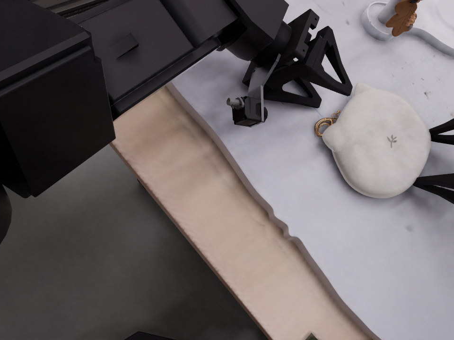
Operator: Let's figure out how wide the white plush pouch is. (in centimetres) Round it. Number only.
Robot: 13
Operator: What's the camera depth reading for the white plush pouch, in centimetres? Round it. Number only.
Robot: 52
